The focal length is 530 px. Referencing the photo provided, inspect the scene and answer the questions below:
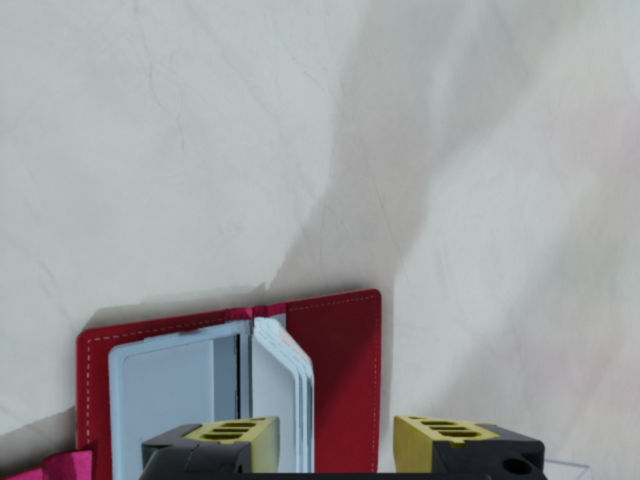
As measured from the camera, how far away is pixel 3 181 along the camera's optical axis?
16.9 centimetres

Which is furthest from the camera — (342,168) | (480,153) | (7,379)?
(480,153)

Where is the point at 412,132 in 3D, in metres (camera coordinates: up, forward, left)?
(0.059, 0.288, -0.051)

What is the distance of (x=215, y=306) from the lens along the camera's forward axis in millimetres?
222

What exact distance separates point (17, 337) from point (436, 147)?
22.7 cm

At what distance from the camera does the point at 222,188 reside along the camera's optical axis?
21.8cm

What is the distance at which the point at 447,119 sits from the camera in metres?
0.306

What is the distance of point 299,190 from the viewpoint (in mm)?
243

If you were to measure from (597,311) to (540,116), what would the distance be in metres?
0.196

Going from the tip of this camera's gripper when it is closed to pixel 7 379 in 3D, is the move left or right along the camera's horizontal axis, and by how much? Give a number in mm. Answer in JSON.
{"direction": "left", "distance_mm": 109}

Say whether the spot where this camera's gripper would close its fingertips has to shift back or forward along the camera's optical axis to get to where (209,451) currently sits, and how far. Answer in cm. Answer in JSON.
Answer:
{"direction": "back", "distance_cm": 7.5}

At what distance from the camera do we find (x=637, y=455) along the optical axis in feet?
1.830

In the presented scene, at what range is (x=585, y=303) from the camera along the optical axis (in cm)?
44.4

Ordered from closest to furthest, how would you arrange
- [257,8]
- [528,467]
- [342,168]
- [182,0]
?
[528,467]
[182,0]
[257,8]
[342,168]

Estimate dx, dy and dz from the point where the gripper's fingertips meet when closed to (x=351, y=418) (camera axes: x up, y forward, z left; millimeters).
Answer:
(-23, 83, -11)

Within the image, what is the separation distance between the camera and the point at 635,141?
1.560 ft

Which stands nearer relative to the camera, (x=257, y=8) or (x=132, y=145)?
(x=132, y=145)

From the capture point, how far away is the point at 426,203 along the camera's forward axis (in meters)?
0.301

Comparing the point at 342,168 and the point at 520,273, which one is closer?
the point at 342,168

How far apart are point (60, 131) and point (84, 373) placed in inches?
3.34

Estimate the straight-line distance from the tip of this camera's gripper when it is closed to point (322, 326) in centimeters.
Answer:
7.1

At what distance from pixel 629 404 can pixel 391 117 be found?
0.438m

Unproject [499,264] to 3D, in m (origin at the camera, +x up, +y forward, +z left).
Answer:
(-0.017, 0.355, -0.121)

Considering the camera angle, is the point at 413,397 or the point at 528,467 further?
the point at 413,397

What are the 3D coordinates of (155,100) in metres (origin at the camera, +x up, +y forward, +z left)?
(0.052, 0.197, 0.062)

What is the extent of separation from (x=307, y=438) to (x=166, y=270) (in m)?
0.085
